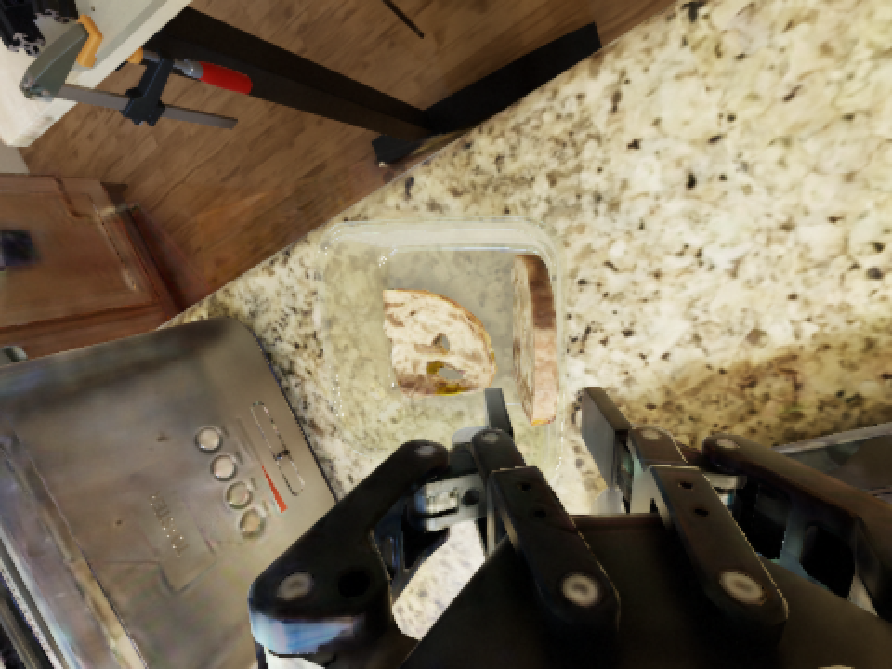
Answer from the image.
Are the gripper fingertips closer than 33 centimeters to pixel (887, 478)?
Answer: Yep
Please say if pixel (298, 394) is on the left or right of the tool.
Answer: Left
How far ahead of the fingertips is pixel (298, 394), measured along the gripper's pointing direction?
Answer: 222 millimeters
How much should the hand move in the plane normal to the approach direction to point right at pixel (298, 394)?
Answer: Left: 183 millimeters, down: 87 millimeters
